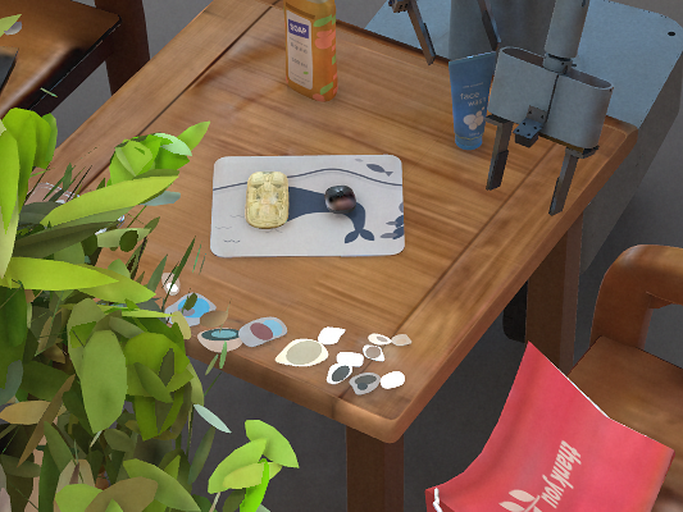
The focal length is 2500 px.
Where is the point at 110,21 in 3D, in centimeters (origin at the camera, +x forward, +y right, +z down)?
(406.2, -37.5, -38.2)

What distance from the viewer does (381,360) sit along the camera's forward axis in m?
3.241

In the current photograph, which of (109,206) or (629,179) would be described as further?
(629,179)

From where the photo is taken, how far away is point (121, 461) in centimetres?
286.1

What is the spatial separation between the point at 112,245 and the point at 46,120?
0.307 m

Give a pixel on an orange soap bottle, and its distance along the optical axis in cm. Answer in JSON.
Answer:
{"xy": [301, 72], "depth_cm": 362.3}

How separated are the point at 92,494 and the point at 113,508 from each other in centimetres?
3.8

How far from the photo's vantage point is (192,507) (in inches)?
92.07

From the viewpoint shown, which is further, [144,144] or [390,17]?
[390,17]

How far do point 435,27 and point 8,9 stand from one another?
0.702m

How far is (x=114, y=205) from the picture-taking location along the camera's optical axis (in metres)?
2.592

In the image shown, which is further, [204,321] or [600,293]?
[600,293]

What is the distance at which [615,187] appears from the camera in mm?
3913

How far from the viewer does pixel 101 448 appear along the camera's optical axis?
2.759m

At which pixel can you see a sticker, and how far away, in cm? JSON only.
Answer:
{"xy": [306, 356], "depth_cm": 324.8}

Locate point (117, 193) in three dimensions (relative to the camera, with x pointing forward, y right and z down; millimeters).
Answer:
(2602, -233, -65)

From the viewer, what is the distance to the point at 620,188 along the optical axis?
3.945 metres

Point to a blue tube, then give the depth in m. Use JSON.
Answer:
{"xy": [468, 91], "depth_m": 3.487}

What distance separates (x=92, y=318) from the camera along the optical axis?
8.419ft

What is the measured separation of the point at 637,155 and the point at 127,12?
2.810 ft
